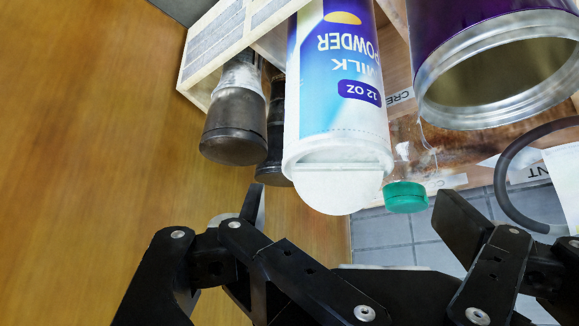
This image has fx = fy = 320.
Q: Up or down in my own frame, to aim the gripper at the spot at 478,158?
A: down
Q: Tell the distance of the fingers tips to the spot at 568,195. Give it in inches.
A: 7
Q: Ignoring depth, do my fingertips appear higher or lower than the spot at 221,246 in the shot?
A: higher
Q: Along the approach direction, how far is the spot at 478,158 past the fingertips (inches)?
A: 8
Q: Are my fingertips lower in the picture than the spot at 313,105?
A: yes
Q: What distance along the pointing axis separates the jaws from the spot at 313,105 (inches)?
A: 2
